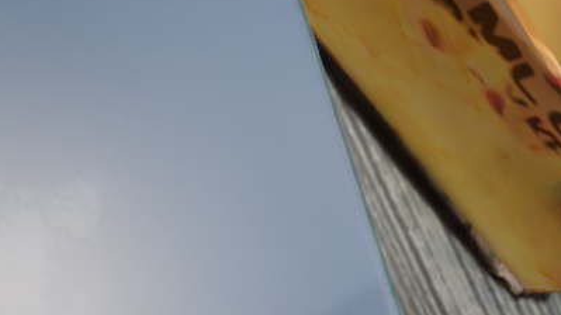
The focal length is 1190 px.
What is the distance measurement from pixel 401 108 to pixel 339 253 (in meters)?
0.91

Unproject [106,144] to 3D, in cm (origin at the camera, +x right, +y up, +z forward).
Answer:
(-4.9, 0.4, 33.7)

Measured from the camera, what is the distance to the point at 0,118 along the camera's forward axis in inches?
12.99

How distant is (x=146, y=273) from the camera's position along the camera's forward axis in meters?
0.34

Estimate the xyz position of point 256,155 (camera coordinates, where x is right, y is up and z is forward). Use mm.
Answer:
(-7, 1, 350)

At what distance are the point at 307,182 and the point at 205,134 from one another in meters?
0.03

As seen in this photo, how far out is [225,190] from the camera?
346mm

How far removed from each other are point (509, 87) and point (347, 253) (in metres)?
0.68

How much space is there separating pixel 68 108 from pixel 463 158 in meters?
0.91

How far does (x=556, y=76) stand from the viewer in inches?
36.42

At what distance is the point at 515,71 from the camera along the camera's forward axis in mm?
973

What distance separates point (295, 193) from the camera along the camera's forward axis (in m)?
0.35

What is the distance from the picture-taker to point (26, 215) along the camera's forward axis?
32.9 centimetres

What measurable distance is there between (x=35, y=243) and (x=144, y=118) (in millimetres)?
46

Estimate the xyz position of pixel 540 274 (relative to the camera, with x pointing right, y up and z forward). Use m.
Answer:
(0.283, -0.128, 1.274)

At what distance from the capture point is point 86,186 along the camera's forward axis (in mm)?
335

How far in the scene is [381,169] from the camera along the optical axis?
1.31 metres
